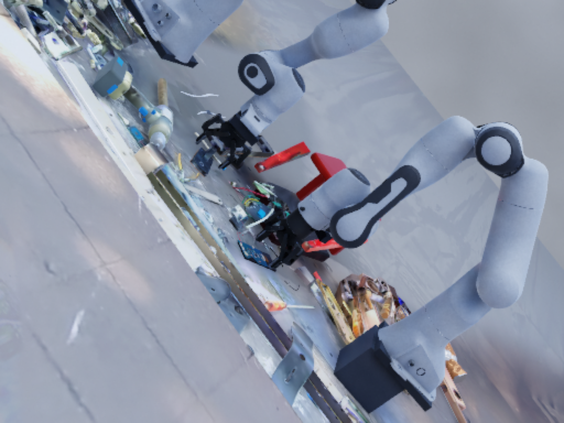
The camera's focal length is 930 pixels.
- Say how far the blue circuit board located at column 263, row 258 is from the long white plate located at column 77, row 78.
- 0.67 m
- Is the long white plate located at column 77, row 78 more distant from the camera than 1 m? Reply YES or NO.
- YES
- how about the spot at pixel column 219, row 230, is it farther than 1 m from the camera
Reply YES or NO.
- YES
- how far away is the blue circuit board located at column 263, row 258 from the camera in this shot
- 2.46 m
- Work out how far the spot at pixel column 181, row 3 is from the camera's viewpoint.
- 2.46 m
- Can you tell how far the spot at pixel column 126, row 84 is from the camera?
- 2.32 m
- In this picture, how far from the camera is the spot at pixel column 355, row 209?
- 2.24 m
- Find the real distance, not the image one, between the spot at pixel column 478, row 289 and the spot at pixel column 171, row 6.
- 1.09 m
